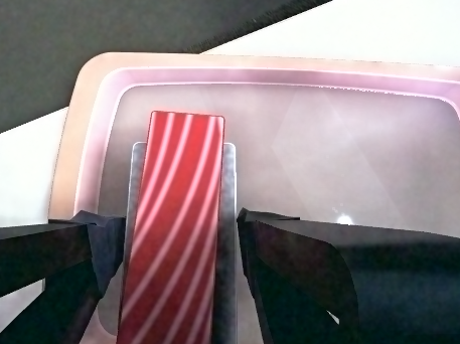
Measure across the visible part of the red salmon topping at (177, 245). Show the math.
True size ≈ 2.5 cm
Edge pixels: (132, 241), (217, 249)
Size in the image = √((217 - 132)² + (249 - 241)²) = 85 px
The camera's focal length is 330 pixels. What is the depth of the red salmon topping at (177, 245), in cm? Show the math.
Distance = focal length · true size / size in the image = 330 · 2.5 / 85 = 9.7 cm
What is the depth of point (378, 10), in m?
0.191
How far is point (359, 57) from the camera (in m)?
0.183
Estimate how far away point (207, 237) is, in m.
0.095
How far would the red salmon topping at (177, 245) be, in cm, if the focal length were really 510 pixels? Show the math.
Distance = focal length · true size / size in the image = 510 · 2.5 / 85 = 15.0 cm
